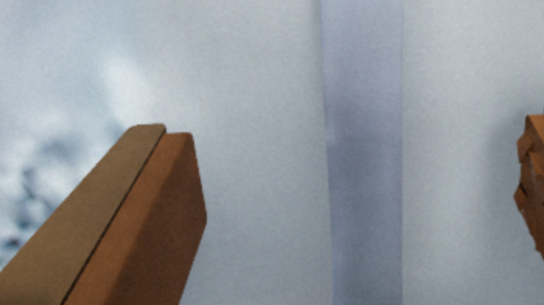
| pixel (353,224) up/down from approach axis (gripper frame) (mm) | 12 down |
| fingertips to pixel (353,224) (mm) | 13 |
